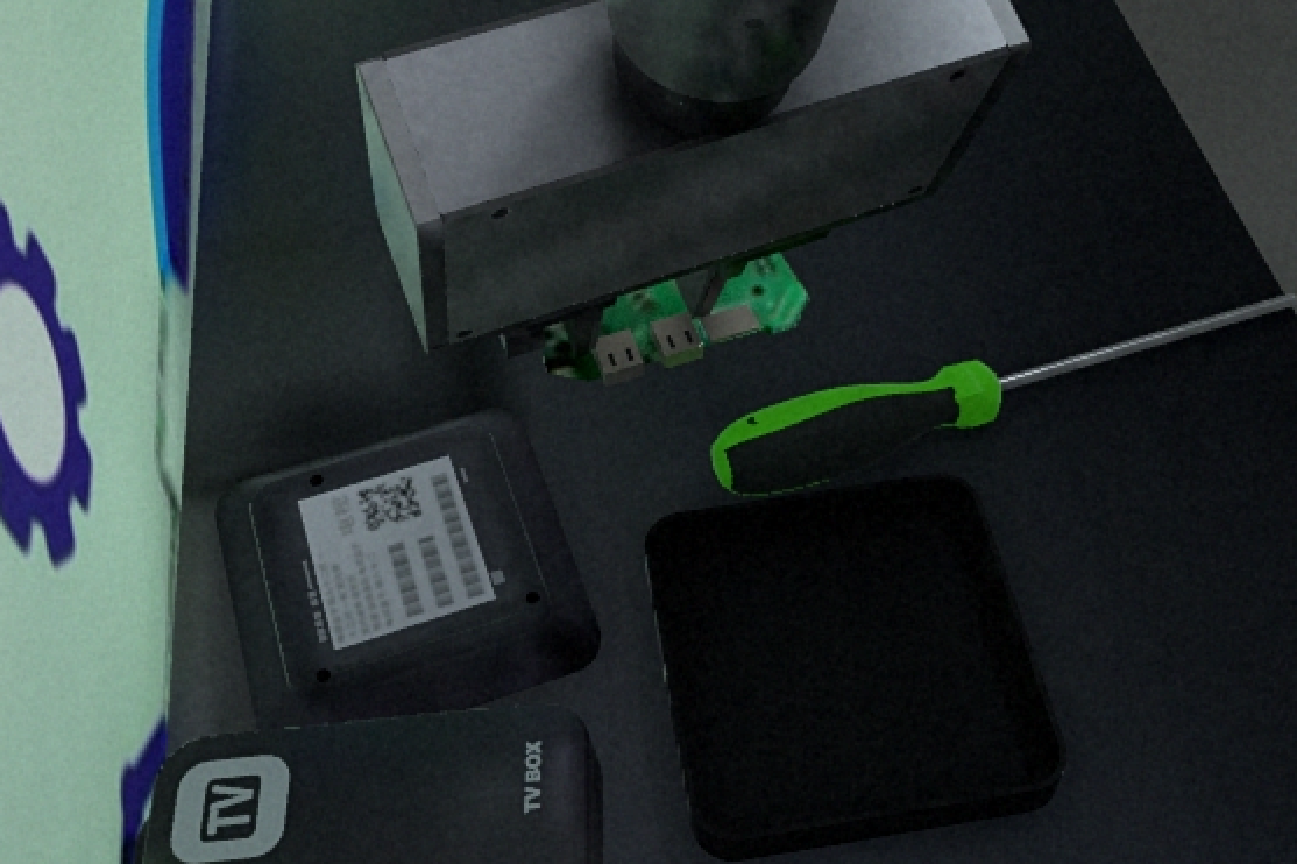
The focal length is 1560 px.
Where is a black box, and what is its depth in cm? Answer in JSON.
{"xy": [397, 627], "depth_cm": 48.5}
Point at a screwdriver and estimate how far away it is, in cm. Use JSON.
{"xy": [753, 450], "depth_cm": 51.0}
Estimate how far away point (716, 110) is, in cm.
33.9
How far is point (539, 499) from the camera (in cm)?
52.5
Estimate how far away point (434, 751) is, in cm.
39.8
